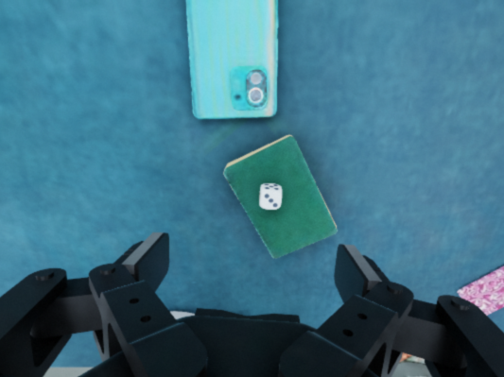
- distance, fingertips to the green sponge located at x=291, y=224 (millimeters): 116
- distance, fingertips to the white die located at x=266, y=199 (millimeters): 86
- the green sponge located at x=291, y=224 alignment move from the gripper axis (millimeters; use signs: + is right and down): 33, 24
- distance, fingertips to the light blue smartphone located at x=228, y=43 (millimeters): 163
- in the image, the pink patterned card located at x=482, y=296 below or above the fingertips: below
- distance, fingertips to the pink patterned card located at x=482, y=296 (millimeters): 329
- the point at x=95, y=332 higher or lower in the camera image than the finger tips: lower
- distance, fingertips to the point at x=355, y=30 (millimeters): 193
